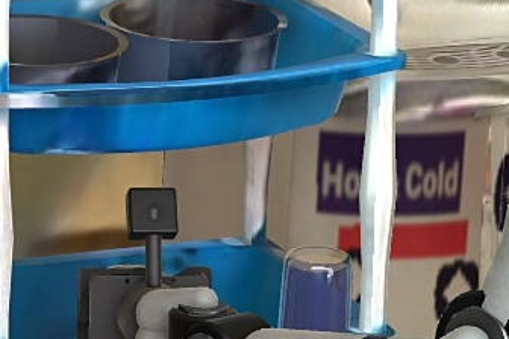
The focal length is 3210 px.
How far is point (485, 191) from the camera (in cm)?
314.4
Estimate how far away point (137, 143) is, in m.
2.749
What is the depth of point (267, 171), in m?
3.101
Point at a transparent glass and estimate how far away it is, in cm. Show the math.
Position in the image: (329, 306)
Opposite edges: (281, 285), (352, 290)
Size in the image = √((352 − 281)² + (290 − 285)²) = 71 px
Real size ≈ 6.4 cm
Distance from the camera = focal length × real size / size in the image = 3210 × 6.4 / 71 = 289.4 cm
